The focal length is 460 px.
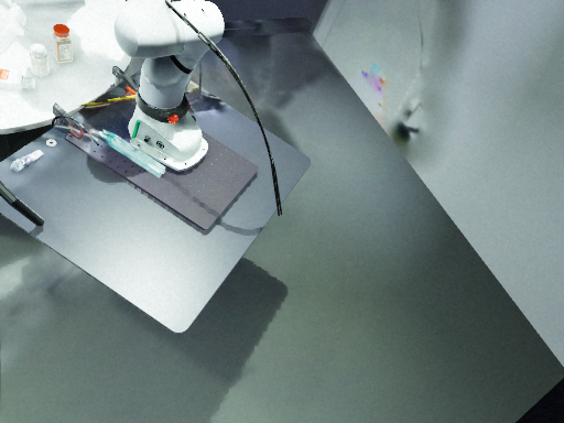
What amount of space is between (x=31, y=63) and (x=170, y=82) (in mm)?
516

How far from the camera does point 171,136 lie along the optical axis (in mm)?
1181

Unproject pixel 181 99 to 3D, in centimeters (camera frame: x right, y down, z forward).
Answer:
(-25.7, -28.5, 116.1)

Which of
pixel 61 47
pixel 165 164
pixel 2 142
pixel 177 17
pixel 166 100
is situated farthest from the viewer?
pixel 2 142

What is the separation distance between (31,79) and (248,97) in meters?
0.710

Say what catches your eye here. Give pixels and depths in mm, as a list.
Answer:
- spice jar (61, 46): 1340 mm
- small container (41, 68): 1312 mm
- white bottle (15, 77): 1262 mm

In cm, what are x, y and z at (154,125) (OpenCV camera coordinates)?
(-32.7, -22.2, 117.0)

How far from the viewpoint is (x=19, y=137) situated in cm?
199.3

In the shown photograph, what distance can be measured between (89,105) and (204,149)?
342 mm

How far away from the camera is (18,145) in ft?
6.447

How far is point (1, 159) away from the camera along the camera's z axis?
190.4cm

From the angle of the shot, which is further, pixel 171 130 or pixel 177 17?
pixel 171 130

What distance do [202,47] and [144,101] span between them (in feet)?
0.683

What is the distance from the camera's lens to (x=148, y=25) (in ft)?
3.061

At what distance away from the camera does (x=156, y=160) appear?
1.220 metres

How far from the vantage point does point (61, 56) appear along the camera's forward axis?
1.367 meters

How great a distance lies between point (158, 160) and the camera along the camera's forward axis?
121.9 centimetres

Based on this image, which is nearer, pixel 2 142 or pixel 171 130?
pixel 171 130
